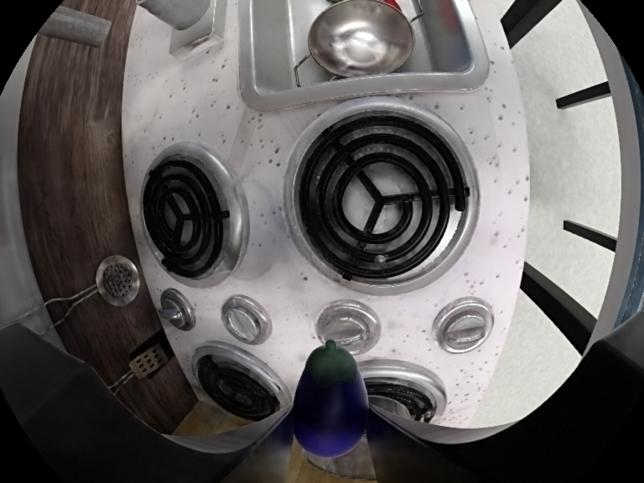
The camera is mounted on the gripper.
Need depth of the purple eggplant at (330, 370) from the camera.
8.0 centimetres.
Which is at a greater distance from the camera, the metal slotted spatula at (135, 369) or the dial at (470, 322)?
The metal slotted spatula.
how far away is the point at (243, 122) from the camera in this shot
16.2 centimetres.
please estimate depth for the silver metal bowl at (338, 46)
18.3 centimetres.
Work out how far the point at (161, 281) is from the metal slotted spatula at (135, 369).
11.0 centimetres.
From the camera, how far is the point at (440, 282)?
15.9 centimetres.
